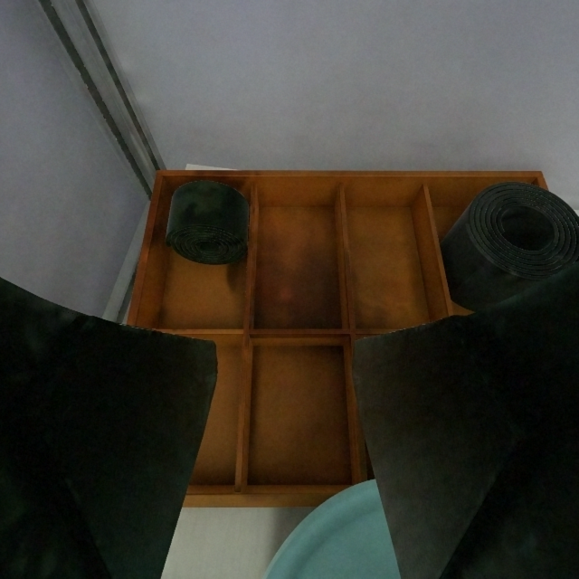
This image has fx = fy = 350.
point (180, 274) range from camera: 0.309 m.
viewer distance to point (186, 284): 0.305 m.
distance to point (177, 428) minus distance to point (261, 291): -0.232 m.
